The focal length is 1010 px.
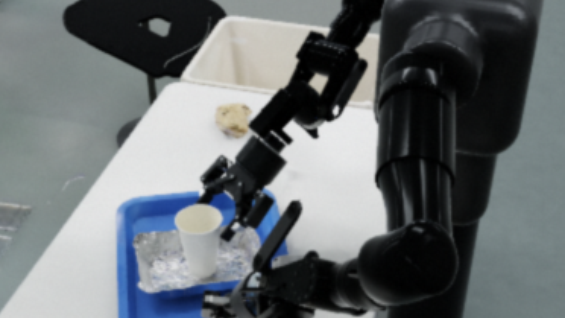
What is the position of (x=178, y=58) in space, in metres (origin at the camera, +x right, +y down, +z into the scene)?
(-0.290, -0.280, 2.829)

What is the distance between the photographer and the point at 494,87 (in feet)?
4.144

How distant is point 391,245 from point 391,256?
1.1cm

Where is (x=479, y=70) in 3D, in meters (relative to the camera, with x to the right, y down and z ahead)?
(0.237, -0.106, 1.207)

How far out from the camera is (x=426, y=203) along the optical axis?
1.066 metres

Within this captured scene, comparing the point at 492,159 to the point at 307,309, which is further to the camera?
the point at 492,159

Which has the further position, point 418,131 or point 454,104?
point 454,104

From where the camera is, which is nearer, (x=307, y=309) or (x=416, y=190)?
(x=416, y=190)

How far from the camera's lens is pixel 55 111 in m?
3.547

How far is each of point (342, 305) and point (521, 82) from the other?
1.232 ft

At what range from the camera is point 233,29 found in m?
2.514

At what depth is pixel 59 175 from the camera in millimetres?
3240

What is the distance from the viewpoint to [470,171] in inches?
55.16

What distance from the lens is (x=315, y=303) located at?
3.749 feet

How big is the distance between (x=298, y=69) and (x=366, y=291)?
73.1 centimetres

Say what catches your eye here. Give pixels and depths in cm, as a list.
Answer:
- white paper cup [207, 230]: 172.3 cm
- stool [135, 44]: 289.4 cm
- crumpled beige paper [230, 119]: 206.1 cm

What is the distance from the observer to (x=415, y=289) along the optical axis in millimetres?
988

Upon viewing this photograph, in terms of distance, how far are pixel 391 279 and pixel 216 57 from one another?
152.0 cm
